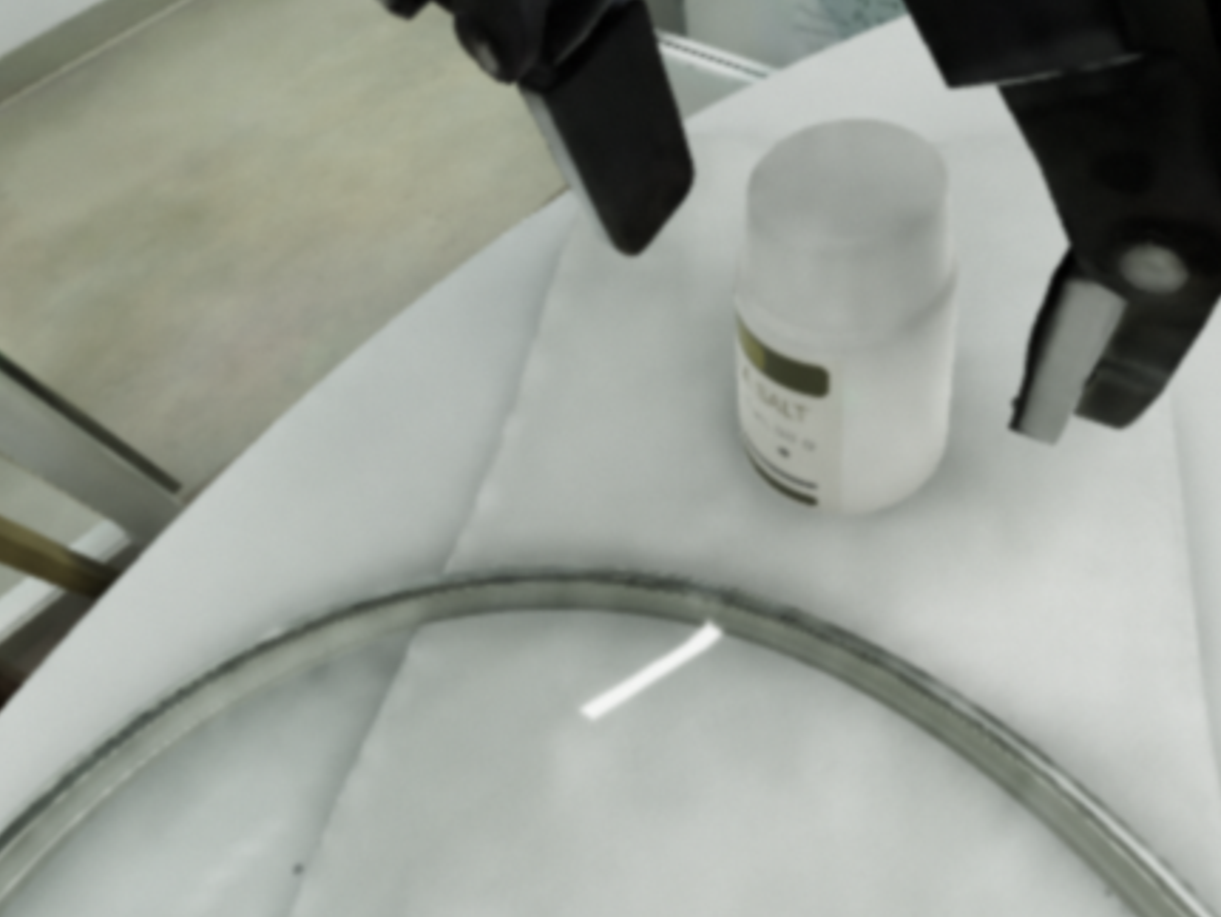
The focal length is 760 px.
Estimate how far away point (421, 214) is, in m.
1.433
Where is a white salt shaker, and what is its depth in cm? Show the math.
Pixel: (816, 390)
Edge pixels: (738, 381), (950, 373)
Apparent size = sqrt((950 - 738)^2 + (381 - 373)^2) = 212 px
Real size ≈ 3.7 cm
Distance = focal length * real size / apparent size = 760 * 3.7 / 212 = 13.3 cm
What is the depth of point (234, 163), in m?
1.664
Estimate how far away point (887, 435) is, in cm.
13.4
